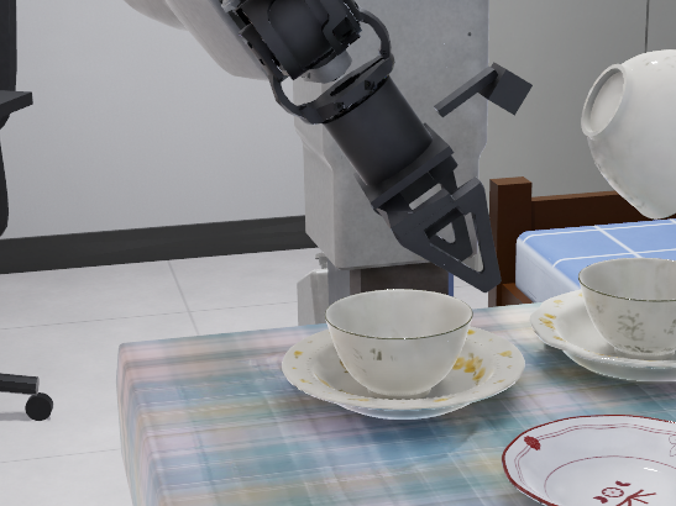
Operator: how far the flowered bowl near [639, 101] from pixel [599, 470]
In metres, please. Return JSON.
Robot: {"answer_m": 0.299}
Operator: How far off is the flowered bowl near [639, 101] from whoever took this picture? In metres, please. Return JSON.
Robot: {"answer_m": 1.045}
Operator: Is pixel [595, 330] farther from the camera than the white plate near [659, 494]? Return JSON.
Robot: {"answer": true}
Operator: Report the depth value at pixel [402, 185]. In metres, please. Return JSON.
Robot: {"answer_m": 0.991}
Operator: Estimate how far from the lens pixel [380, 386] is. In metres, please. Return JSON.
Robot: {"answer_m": 1.277}
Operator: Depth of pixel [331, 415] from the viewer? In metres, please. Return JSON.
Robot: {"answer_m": 1.286}
